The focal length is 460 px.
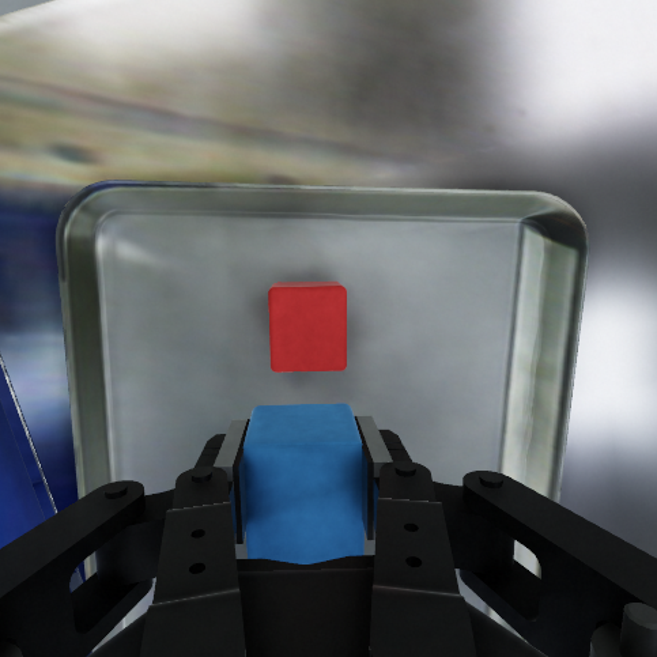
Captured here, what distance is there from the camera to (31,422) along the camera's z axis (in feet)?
0.815

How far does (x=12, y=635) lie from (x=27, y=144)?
23.3 centimetres

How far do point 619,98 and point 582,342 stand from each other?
12.5cm

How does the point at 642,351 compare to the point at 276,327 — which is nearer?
the point at 276,327

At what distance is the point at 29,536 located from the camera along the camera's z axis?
8.4cm

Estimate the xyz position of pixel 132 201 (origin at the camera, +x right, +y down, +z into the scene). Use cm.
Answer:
(-9.8, -6.3, 22.3)

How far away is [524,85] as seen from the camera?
0.777ft

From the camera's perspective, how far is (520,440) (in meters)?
0.266

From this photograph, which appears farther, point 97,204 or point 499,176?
point 499,176

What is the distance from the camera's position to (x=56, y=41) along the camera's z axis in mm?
217

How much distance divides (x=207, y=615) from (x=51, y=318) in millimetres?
231

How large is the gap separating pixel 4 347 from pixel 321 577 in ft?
0.798

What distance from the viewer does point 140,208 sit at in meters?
0.228

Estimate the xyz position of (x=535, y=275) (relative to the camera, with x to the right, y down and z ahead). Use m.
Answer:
(0.109, -0.028, 0.251)

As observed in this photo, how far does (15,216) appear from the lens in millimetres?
229

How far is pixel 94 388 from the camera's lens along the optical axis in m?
0.238

